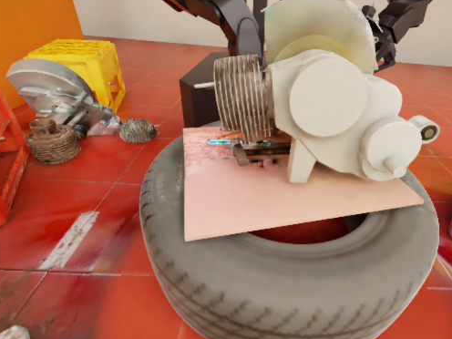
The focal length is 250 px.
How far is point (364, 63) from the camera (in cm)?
46.4
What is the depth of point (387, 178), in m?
0.446
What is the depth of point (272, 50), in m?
0.449
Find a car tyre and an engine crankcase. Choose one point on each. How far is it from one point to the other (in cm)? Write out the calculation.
Car tyre: at (285, 314), depth ≈ 31.5 cm
Engine crankcase: at (330, 55), depth ≈ 37.6 cm
Gap in the image plane ≈ 35.9 cm
Depth gap = 37.6 − 31.5 = 6.1 cm
Straight-line distance = √(gap in the image plane² + depth gap²) = √(35.9² + 6.1²) = 36.4 cm
